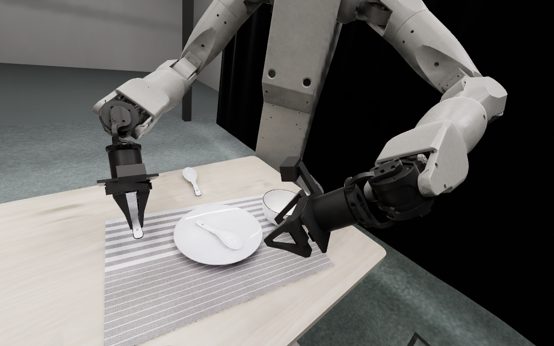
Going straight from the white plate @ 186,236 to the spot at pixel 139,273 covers 0.12 m.
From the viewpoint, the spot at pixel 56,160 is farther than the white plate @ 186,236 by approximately 1.20 m.
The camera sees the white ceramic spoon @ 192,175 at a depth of 0.78 m.
